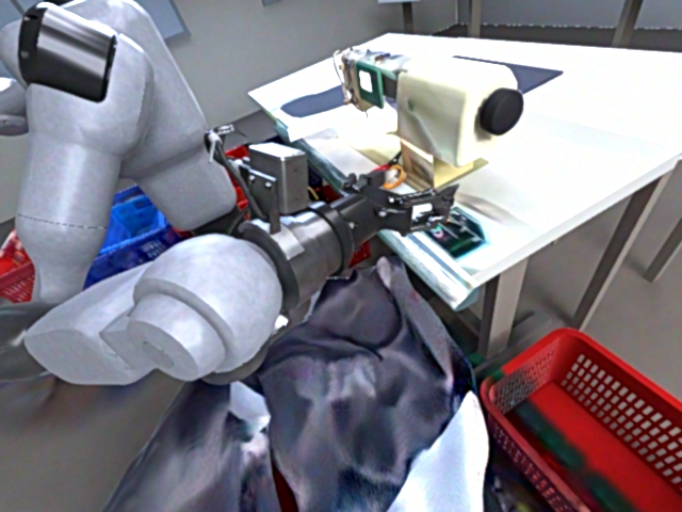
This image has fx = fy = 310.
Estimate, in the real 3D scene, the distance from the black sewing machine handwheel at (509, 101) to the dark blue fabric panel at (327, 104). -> 0.917m
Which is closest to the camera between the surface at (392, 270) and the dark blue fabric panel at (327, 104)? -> the surface at (392, 270)
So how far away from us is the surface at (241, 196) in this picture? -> 1.537m
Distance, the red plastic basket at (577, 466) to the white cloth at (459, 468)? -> 0.719m
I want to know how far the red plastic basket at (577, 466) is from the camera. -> 0.846m
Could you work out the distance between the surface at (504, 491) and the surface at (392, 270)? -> 0.731m
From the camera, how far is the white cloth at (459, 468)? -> 0.412m
